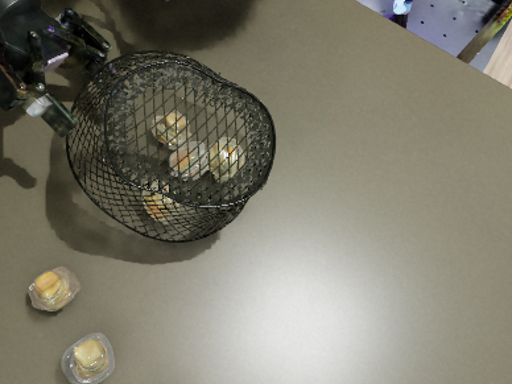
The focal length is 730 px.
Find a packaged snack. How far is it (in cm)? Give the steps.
Location: (90, 356)
Edge pixels: (64, 373), (111, 349)
Size in the image = √((111 − 64)² + (373 − 349)²) = 53 px
Real size ≈ 4.3 cm
Depth = focal length × real size ÷ size in the image = 730 × 4.3 ÷ 53 = 59.2 cm
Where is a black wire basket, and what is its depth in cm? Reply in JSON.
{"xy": [242, 93], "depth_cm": 64.4}
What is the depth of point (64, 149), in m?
0.737
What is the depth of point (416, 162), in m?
0.808
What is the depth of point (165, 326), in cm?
67.8
